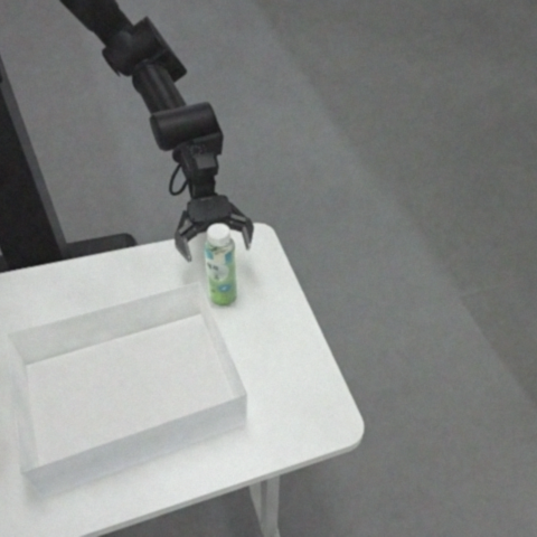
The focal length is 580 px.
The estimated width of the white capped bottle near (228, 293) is 5.6 cm.
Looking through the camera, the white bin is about 97.2 cm away.
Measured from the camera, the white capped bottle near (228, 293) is 112.6 cm away.
